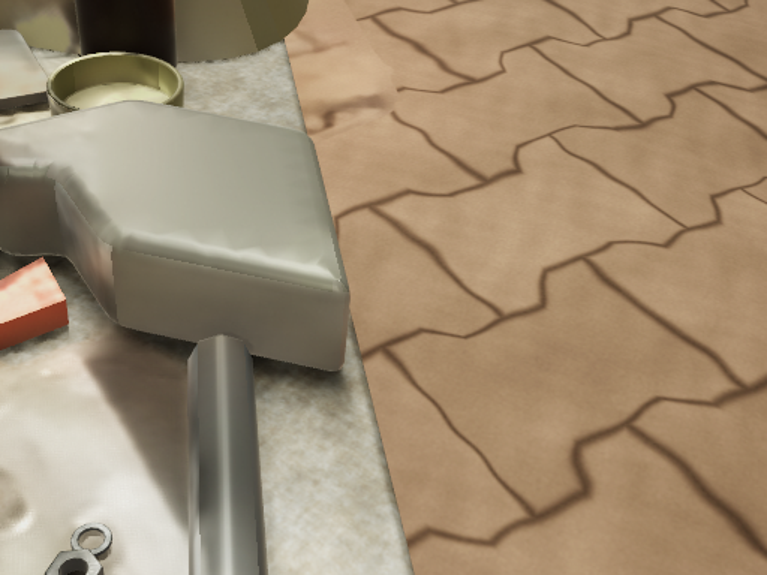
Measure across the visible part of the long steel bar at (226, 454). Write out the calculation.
Actual size ≈ 2.1 cm
Endpoints: (189, 454), (259, 454)
Size in the image = 259 - 189 = 70 px
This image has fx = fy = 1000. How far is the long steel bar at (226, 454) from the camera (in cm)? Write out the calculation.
Depth = focal length * actual size / size in the image = 1000 * 2.1 / 70 = 30.0 cm
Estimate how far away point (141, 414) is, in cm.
33.8
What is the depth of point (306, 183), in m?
0.374
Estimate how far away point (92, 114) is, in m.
0.398
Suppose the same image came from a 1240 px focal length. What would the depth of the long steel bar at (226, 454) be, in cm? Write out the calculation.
Depth = focal length * actual size / size in the image = 1240 * 2.1 / 70 = 37.2 cm
